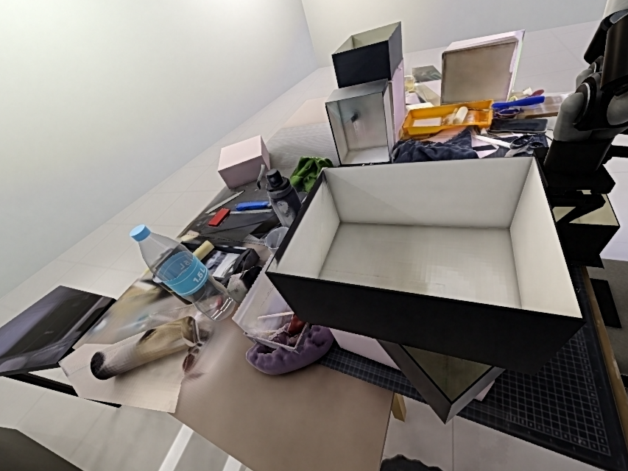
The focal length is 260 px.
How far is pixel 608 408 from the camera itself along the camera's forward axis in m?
0.37

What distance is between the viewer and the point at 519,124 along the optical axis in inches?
34.33

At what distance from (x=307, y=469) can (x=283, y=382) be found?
0.475ft

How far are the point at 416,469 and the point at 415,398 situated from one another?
0.41 metres

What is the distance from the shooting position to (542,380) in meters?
0.41

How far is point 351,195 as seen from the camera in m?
0.41

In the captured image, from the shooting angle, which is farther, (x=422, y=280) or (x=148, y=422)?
(x=148, y=422)

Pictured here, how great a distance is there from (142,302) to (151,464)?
0.94m

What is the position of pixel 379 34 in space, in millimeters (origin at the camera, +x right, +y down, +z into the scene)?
(261, -790, 1003)

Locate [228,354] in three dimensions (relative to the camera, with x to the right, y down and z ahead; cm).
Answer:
(-20.2, 28.3, 61.4)

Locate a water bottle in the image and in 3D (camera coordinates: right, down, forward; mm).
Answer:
(171,257), at (-290, 46, 531)

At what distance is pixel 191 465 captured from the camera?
1.15 meters

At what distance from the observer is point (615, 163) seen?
156.7cm

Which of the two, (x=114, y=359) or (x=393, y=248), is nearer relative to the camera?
(x=393, y=248)

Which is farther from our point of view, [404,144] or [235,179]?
[235,179]

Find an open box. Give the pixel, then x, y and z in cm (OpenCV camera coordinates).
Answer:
(389, 262), at (11.3, 4.0, 37.8)

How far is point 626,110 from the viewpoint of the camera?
237mm

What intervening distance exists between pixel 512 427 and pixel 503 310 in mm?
351

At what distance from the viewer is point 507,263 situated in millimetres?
323
